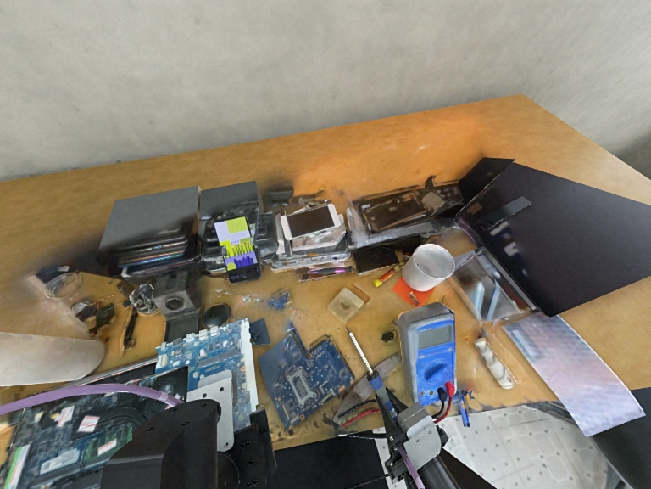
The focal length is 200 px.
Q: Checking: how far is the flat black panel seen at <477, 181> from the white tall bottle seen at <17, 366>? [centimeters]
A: 109.6 cm
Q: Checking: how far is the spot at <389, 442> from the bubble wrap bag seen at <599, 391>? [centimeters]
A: 42.6 cm
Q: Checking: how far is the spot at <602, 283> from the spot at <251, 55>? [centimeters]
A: 109.0 cm
